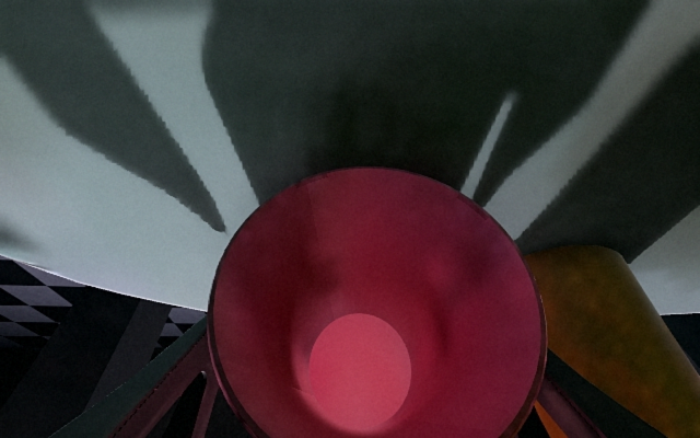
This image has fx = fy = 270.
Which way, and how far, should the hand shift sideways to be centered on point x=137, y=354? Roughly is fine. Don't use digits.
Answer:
Left eighteen centimetres.
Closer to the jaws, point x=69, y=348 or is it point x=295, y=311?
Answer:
Point x=295, y=311.
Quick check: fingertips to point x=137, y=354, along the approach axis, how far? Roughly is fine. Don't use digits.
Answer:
Six centimetres.
